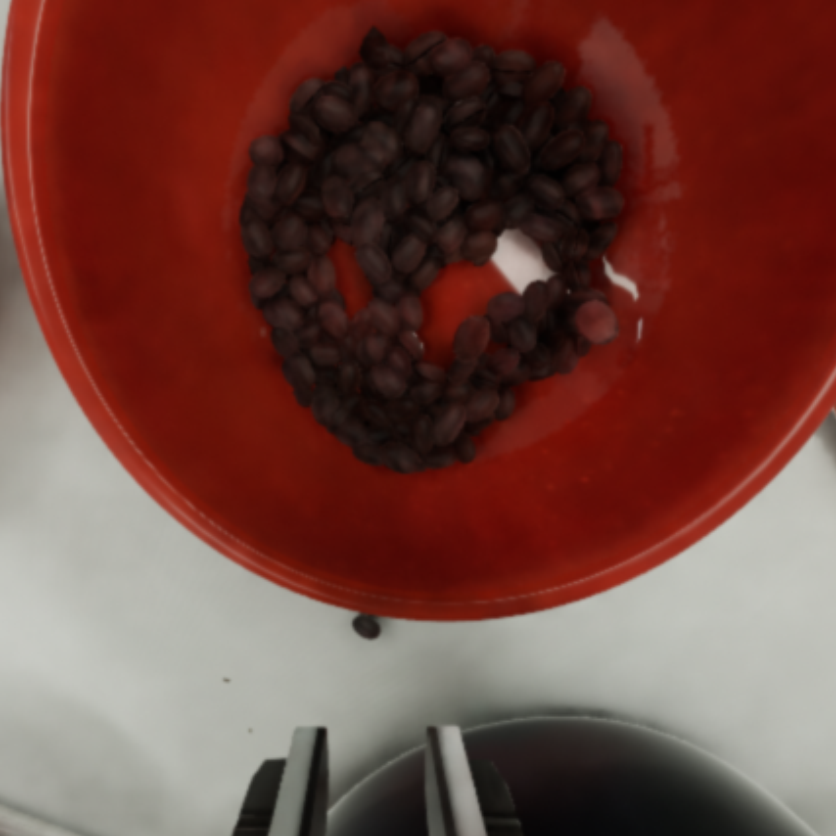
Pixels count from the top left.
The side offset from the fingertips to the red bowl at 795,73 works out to 80 mm right.
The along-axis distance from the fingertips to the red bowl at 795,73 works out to 10 mm.
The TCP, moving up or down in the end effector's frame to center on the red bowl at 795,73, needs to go 140 mm up.
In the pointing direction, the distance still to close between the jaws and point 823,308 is 7 mm.
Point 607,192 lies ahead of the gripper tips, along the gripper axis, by 38 mm.
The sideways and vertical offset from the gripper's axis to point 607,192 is 59 mm right and 130 mm up.
